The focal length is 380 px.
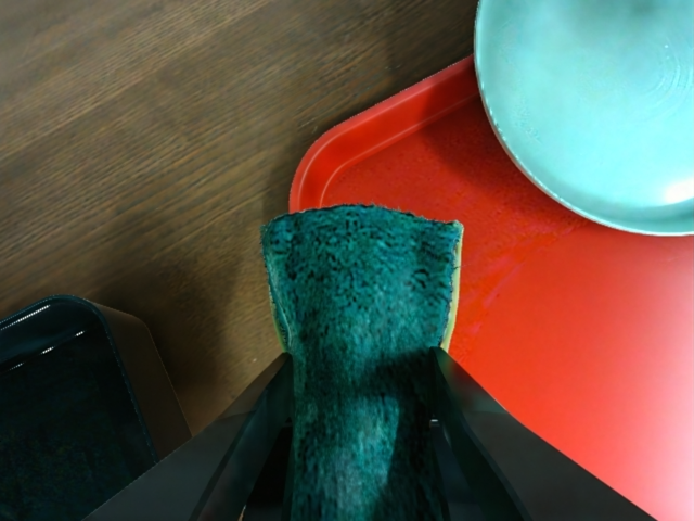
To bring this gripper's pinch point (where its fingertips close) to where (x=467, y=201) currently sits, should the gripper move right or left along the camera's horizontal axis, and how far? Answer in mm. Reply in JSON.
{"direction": "right", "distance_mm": 62}

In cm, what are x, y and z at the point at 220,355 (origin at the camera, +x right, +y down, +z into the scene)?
(-6.7, 5.0, 20.4)

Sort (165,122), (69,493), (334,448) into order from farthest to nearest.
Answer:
(165,122) > (69,493) > (334,448)

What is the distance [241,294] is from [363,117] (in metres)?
0.115

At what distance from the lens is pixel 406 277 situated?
0.090 meters

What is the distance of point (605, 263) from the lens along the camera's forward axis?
201 mm

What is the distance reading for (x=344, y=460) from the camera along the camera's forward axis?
8.3cm

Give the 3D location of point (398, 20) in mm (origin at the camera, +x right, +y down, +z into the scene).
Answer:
(31, -145, 232)

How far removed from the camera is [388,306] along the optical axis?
88mm

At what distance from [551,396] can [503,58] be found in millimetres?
175

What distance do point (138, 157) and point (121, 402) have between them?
13.5cm

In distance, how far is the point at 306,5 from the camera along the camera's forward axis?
0.237 metres

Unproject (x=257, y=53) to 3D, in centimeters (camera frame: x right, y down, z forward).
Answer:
(-5.4, -12.5, 23.3)

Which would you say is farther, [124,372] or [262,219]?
[262,219]

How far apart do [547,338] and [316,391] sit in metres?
0.153

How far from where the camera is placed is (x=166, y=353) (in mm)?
205

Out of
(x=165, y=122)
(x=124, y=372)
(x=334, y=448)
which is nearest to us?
(x=334, y=448)

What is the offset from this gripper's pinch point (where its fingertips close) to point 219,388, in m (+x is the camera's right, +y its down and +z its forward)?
(-0.070, 0.039, 0.105)

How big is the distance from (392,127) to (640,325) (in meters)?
0.164

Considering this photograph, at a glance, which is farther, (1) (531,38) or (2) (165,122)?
(2) (165,122)

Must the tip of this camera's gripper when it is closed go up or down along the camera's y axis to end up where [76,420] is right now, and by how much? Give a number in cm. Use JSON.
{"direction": "down", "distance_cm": 5.1}

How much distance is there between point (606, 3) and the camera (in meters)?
0.203

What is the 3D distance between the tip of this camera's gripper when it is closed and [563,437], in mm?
149

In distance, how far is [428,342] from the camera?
3.62 inches

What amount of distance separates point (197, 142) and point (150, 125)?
0.032 meters

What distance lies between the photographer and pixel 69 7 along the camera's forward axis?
0.243m

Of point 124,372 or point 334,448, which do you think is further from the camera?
point 124,372
